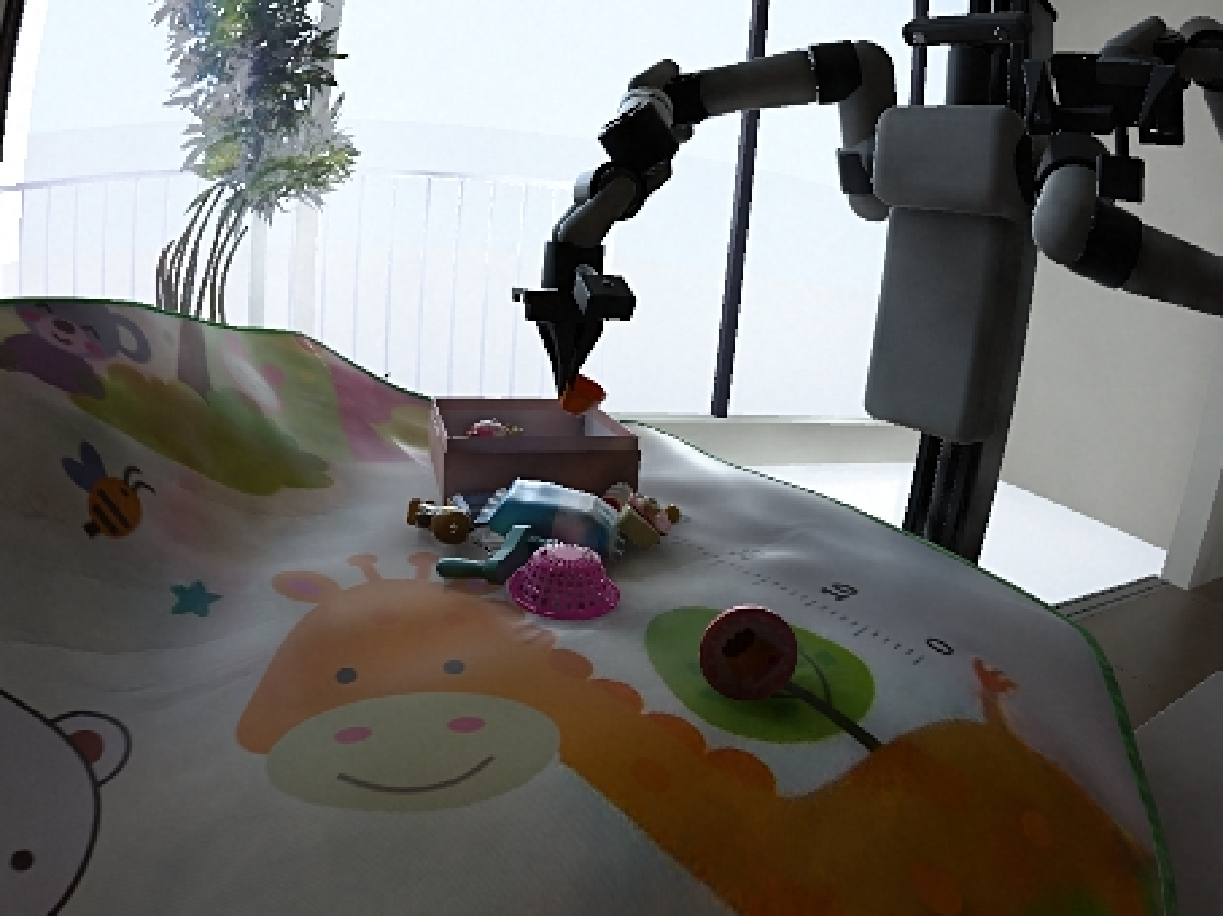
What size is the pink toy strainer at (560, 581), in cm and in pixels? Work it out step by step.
True size ≈ 7.7 cm
Opposite edges: (509, 581), (614, 581)
Size in the image = 614 − 509 = 105 px
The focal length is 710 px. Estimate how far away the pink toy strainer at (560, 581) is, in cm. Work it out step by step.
Distance from the camera = focal length × true size ÷ size in the image = 710 × 7.7 ÷ 105 = 52.1 cm
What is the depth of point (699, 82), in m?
0.799
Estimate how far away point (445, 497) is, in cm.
65.7
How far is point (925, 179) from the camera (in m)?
0.740
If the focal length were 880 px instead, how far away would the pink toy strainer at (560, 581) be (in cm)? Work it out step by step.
Distance from the camera = focal length × true size ÷ size in the image = 880 × 7.7 ÷ 105 = 64.5 cm
